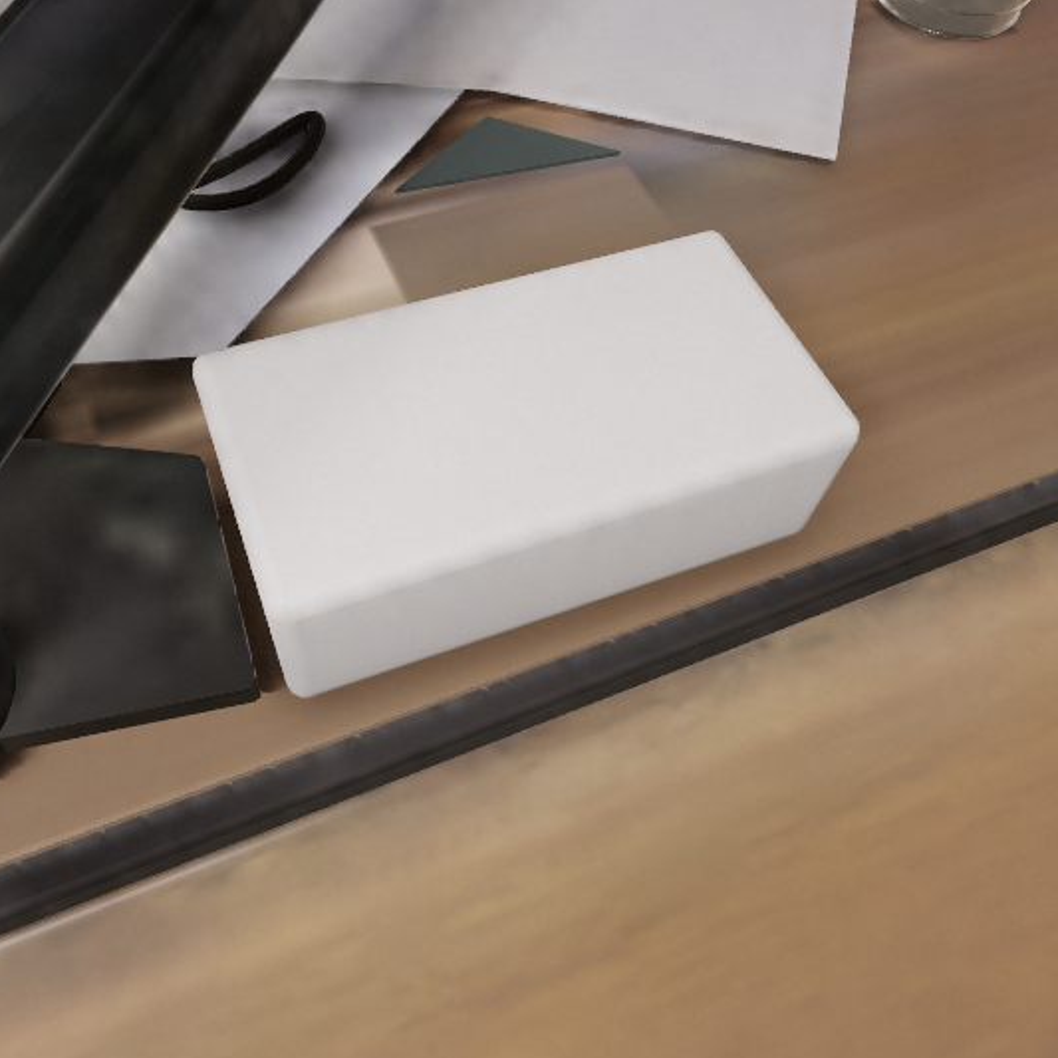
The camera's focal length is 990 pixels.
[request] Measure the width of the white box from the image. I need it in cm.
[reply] approximately 8.1cm
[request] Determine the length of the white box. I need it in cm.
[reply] approximately 13.7cm
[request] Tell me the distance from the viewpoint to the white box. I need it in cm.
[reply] approximately 22.4cm
